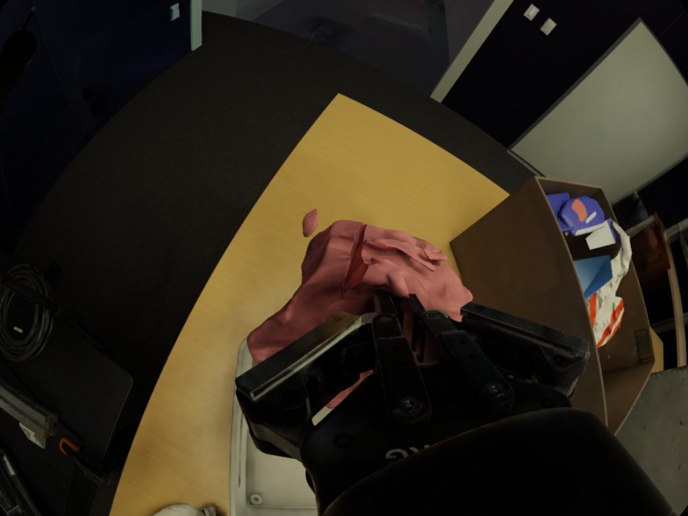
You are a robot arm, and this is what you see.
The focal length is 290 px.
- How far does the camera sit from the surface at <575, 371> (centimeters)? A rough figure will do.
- about 8 cm
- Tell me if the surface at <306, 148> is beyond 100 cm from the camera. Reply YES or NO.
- NO
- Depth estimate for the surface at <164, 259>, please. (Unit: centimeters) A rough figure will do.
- about 111 cm
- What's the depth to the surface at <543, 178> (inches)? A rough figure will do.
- about 16 in
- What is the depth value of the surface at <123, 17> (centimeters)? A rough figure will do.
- about 86 cm
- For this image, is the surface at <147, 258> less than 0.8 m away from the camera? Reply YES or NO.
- NO
